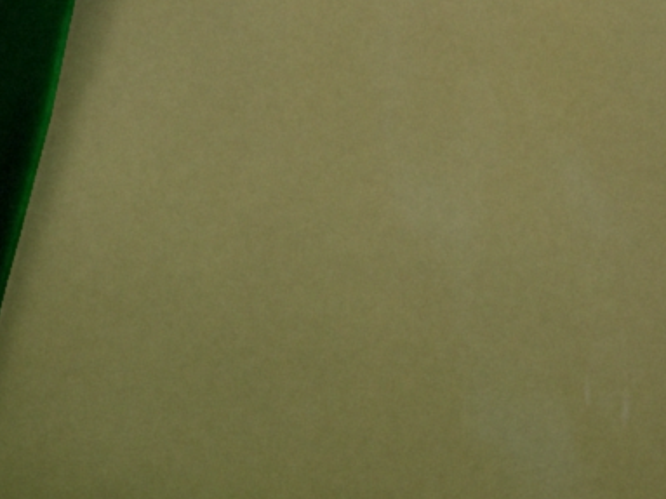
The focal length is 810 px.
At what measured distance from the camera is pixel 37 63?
7.0 centimetres

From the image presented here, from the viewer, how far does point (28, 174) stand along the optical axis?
65 mm

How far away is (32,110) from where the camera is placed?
0.224 ft

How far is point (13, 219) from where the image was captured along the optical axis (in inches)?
2.48

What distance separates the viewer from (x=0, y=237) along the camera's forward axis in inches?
2.45

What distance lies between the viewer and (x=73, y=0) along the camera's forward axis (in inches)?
2.88

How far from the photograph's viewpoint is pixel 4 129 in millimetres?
67
